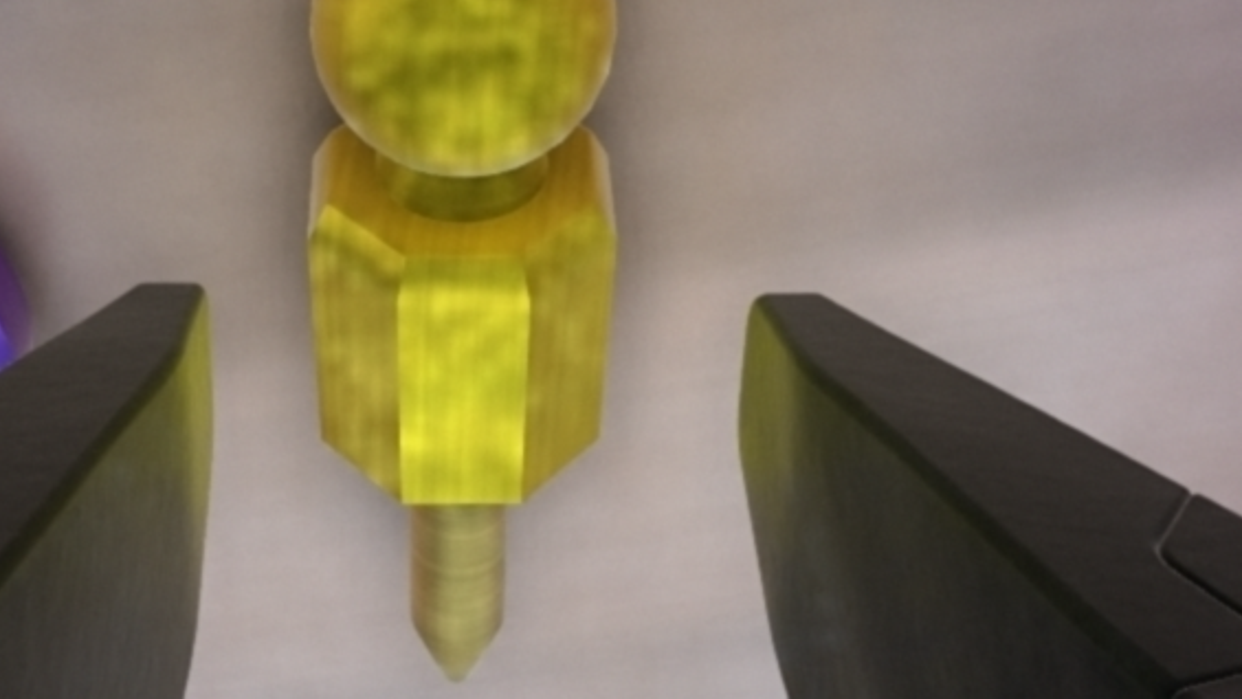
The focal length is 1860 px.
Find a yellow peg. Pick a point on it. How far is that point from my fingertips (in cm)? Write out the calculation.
Where the fingertips would meet: pixel (477, 387), depth: about 11.4 cm
Yellow peg: pixel (497, 187), depth: about 11.9 cm
Forward = object depth - fingertip depth = 11.9 - 11.4 = 0.5 cm
Right of the fingertips: about 0.1 cm
Down from the fingertips: about -1.2 cm
Total distance = sqrt(forward^2 + right^2 + down^2) = sqrt(0.5^2 + 0.1^2 + (-1.2)^2) = 1.3 cm
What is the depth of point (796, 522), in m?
0.099
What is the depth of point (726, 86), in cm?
13.2
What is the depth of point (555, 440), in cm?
13.0
